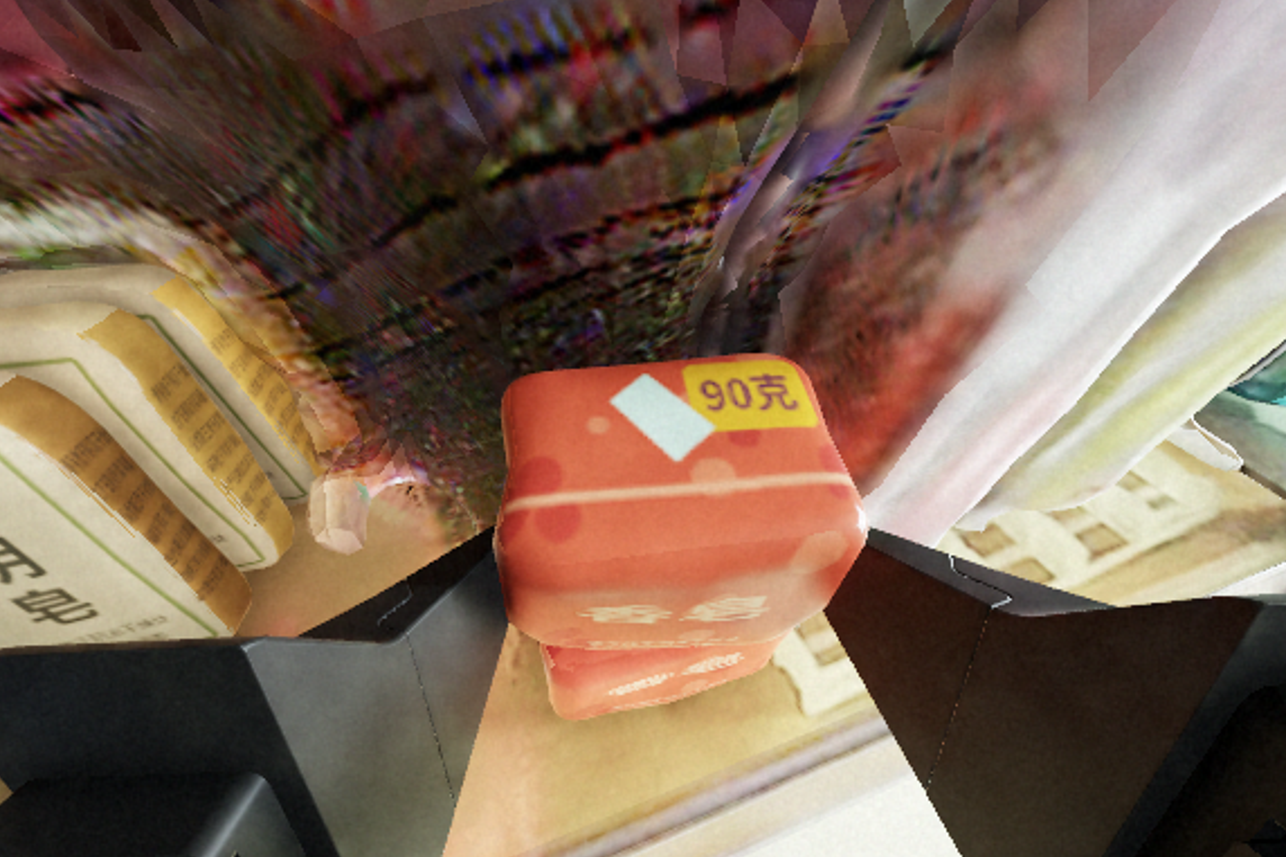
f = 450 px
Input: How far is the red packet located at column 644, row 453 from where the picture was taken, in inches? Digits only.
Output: 3
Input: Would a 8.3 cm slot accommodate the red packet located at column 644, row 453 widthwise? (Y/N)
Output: Y
